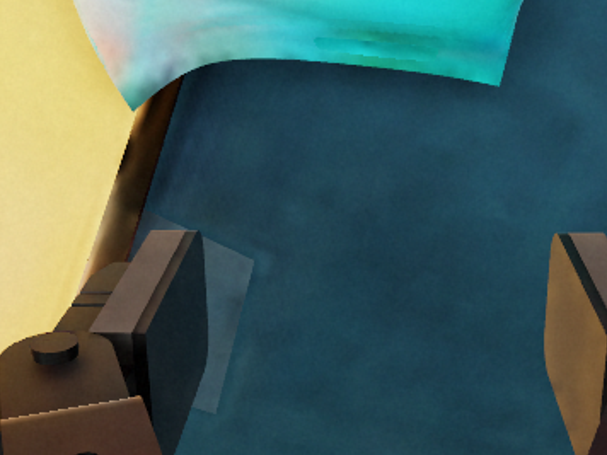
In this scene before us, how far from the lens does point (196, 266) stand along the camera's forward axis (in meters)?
0.151

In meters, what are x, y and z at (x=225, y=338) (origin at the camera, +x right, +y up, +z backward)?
(-0.022, -0.031, -0.295)

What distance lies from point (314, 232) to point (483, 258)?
47mm

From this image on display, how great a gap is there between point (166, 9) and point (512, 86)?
93 mm

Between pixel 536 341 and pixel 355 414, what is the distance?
5.6 centimetres

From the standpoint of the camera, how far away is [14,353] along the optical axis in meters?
0.114

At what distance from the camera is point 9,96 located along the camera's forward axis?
26.6 cm

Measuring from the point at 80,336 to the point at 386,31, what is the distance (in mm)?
137

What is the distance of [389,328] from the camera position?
0.295 m

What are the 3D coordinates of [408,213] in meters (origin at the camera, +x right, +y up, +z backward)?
(0.028, 0.004, -0.282)

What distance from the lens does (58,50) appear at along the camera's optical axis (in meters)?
0.261

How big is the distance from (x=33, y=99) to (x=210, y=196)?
0.050 m

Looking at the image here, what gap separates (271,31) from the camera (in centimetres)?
23.5

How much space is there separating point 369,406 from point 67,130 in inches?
4.53

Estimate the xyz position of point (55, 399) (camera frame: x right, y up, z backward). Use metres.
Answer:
(-0.024, -0.017, -0.104)

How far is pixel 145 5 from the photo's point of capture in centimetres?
22.4

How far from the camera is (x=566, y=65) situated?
0.874ft

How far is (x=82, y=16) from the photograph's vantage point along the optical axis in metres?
0.228
